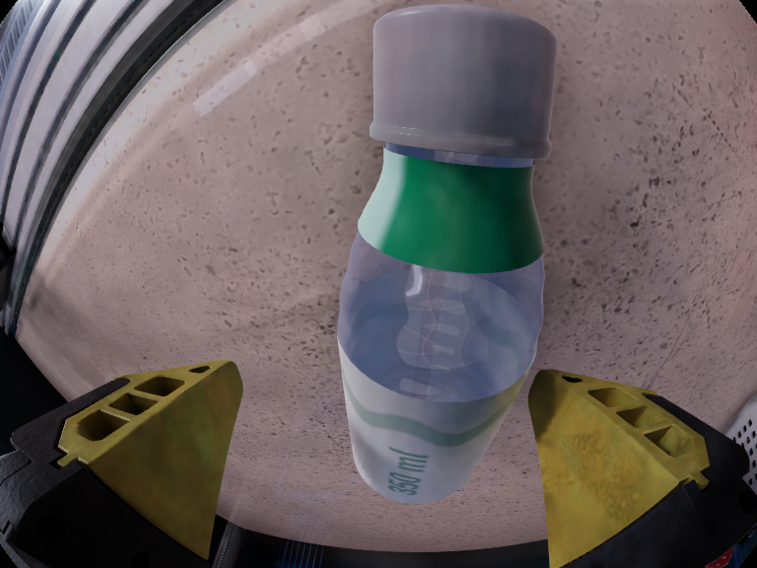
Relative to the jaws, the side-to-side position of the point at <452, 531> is 96 mm right.
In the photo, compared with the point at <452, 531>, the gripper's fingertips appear higher.
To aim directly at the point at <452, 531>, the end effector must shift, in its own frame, down.
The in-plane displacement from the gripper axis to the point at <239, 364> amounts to 82 mm left and 45 mm down.
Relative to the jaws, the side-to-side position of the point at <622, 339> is 114 mm right.
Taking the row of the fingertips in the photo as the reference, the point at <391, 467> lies below it.
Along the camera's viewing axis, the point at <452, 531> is 328 mm out.
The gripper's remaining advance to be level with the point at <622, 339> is 29 mm.
